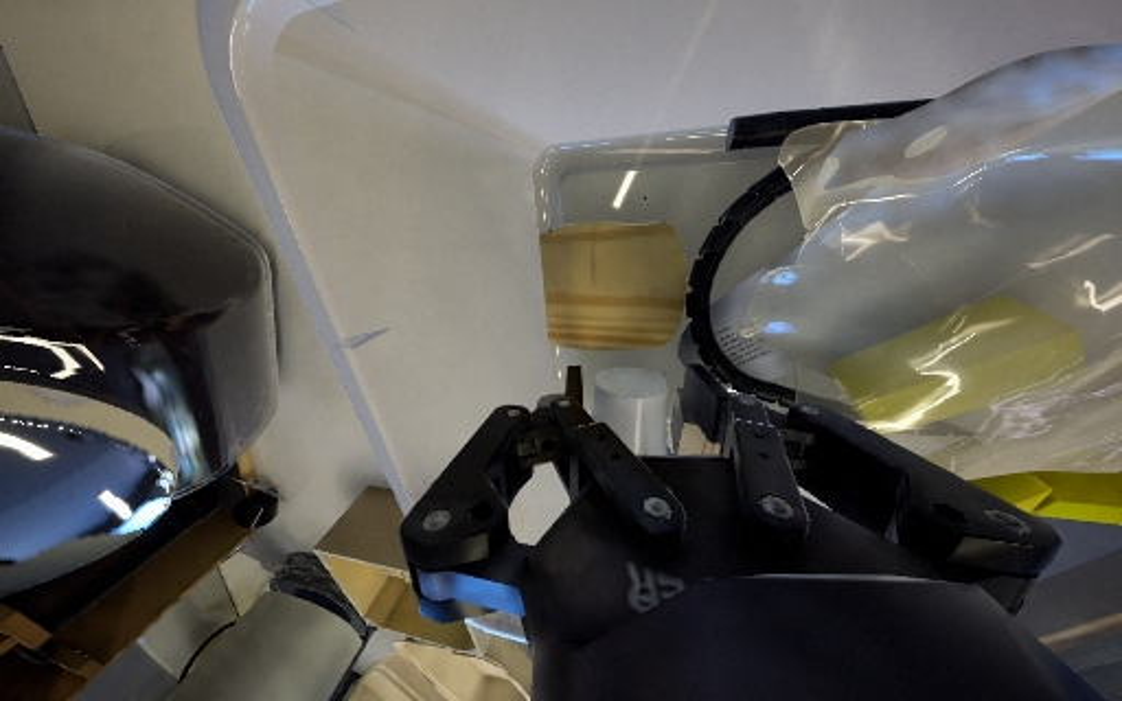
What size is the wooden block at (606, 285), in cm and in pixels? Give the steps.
True size ≈ 6.9 cm
Edges: (543, 287), (688, 283)
Size in the image = √((688 − 543)² + (287 − 283)²) = 145 px
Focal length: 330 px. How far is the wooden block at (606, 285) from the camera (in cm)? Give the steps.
Depth = focal length × true size ÷ size in the image = 330 × 6.9 ÷ 145 = 15.7 cm
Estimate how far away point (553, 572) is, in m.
0.06
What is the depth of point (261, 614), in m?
0.38
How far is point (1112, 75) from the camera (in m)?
0.07
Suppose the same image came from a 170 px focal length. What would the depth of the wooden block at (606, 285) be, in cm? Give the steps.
Depth = focal length × true size ÷ size in the image = 170 × 6.9 ÷ 145 = 8.1 cm
